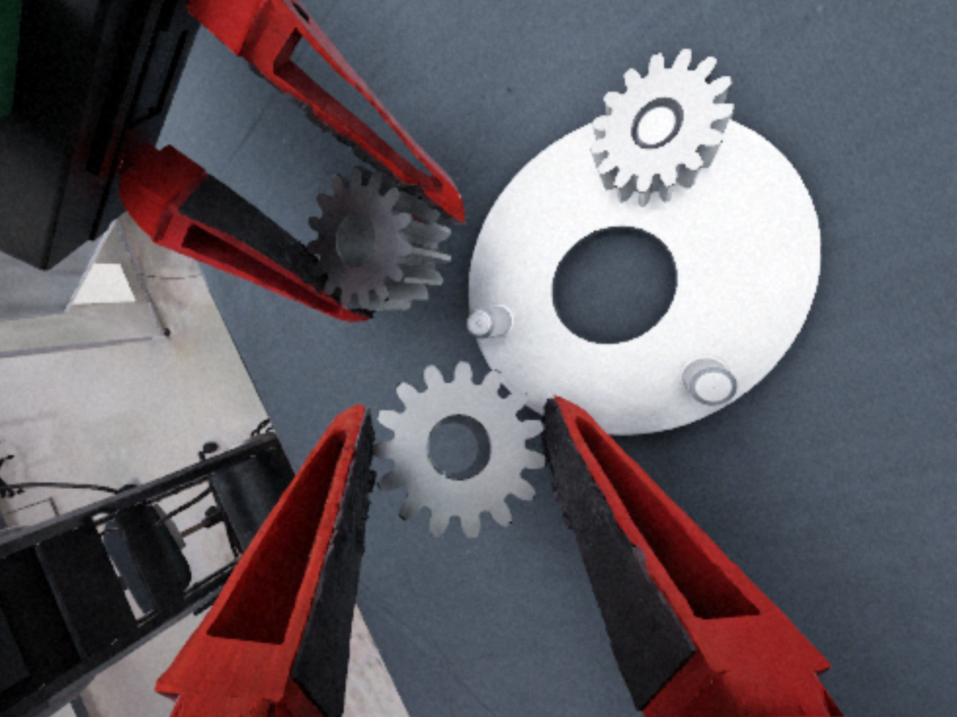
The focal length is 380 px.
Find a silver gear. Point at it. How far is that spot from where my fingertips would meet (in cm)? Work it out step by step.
Where the fingertips would meet: pixel (456, 420), depth ≈ 10.4 cm
Silver gear: pixel (413, 446), depth ≈ 9.0 cm
Forward = object depth - fingertip depth = 9.0 - 10.4 = -1.4 cm
Right of the fingertips ≈ -1.1 cm
Down from the fingertips ≈ 0.5 cm
Total distance = √(forward² + right² + down²) = √((-1.4)² + (-1.1)² + 0.5²) = 1.8 cm
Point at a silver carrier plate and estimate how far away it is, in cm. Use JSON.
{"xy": [764, 280], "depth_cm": 14.3}
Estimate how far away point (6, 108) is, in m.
0.073
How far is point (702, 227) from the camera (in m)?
0.149
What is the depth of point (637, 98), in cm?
13.0
